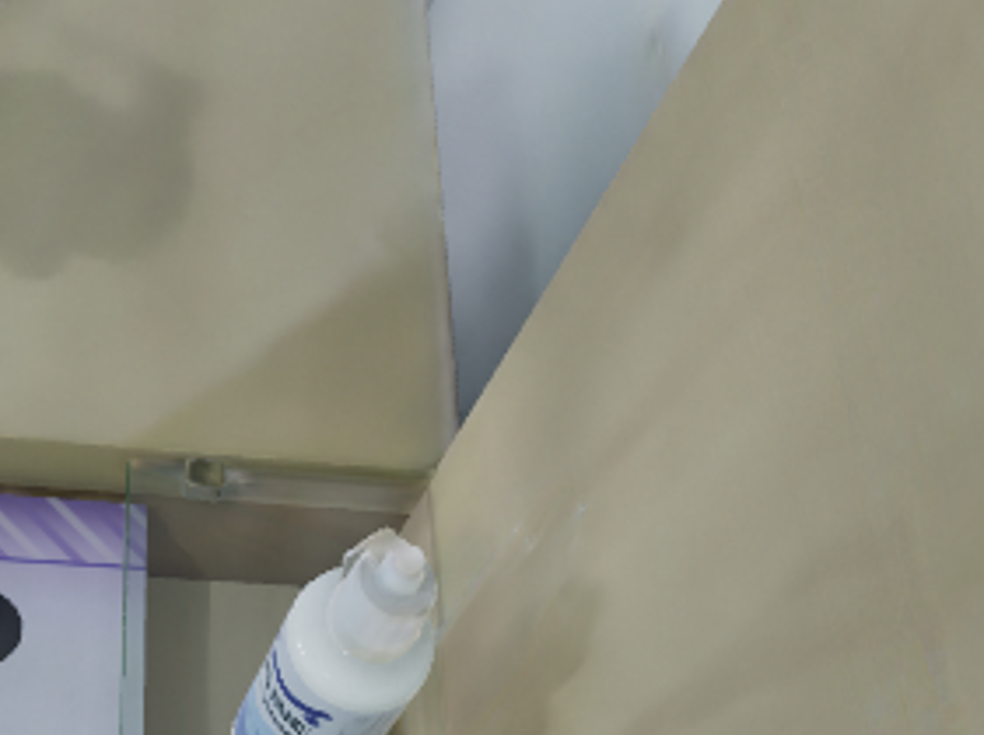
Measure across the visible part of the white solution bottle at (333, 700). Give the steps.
Actual size ≈ 4.2 cm
Endpoints: (264, 661), (388, 731)
Size in pixels = √((388 − 264)² + (731 − 661)²) = 142 px
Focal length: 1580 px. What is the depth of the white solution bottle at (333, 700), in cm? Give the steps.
Depth = focal length × actual size / size in pixels = 1580 × 4.2 / 142 = 46.7 cm
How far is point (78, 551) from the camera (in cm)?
58.9
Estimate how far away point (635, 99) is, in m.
0.89
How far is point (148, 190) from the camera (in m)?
0.65
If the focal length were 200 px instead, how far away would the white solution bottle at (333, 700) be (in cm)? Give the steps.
Depth = focal length × actual size / size in pixels = 200 × 4.2 / 142 = 5.9 cm
